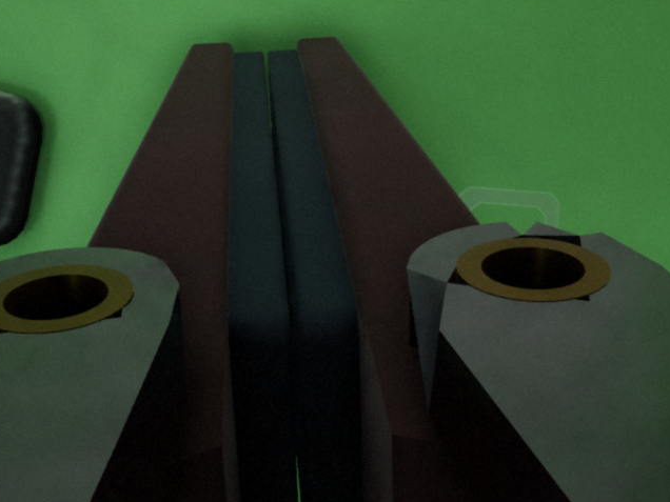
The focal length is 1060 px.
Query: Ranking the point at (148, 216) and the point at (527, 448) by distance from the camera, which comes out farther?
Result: the point at (148, 216)
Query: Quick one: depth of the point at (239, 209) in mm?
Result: 65 mm
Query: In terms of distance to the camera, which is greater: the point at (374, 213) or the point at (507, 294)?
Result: the point at (374, 213)
